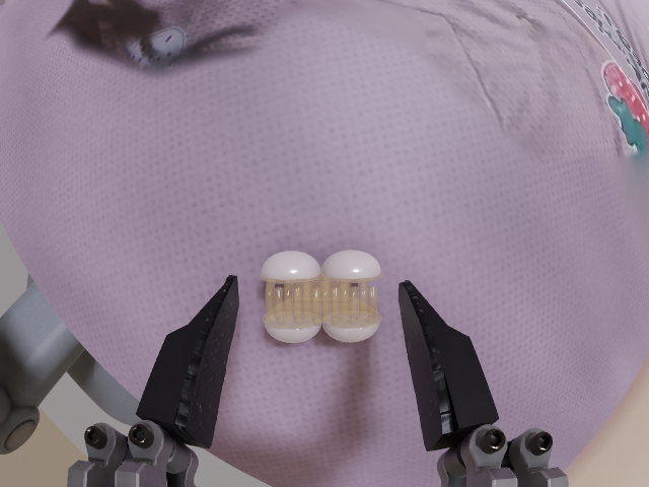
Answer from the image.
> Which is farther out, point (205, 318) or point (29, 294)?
Point (29, 294)
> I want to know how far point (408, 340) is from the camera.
86 millimeters
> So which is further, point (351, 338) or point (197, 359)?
Point (351, 338)
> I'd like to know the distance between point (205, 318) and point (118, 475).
52 millimeters
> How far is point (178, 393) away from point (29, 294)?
592 millimeters
